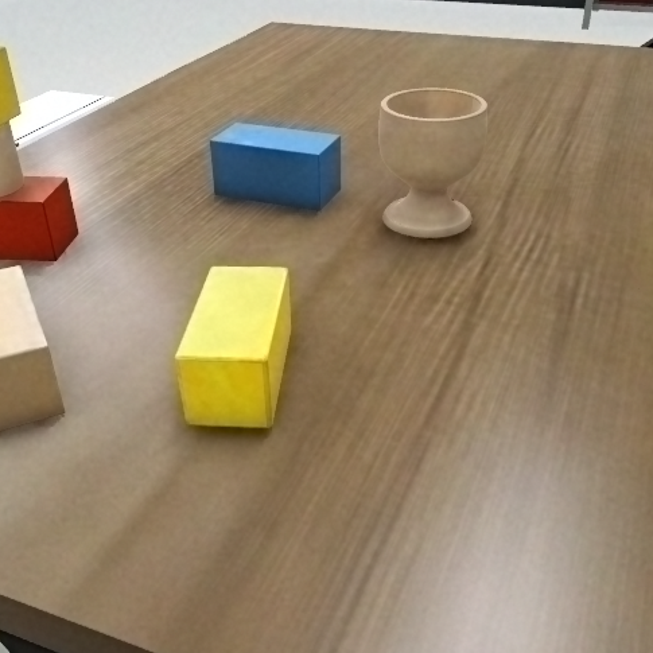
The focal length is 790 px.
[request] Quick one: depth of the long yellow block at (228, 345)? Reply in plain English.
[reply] Around 25.4 cm.
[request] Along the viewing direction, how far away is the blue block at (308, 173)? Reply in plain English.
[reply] Its depth is about 39.5 cm.
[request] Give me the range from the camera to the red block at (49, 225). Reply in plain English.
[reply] 35.5 cm from the camera.
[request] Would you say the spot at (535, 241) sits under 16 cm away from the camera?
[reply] No.
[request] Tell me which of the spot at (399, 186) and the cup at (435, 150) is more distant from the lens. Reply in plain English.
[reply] The spot at (399, 186), it's more distant.
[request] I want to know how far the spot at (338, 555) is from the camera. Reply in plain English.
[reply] 21.6 cm from the camera.
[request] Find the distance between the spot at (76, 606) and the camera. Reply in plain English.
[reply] Depth: 20.3 cm.
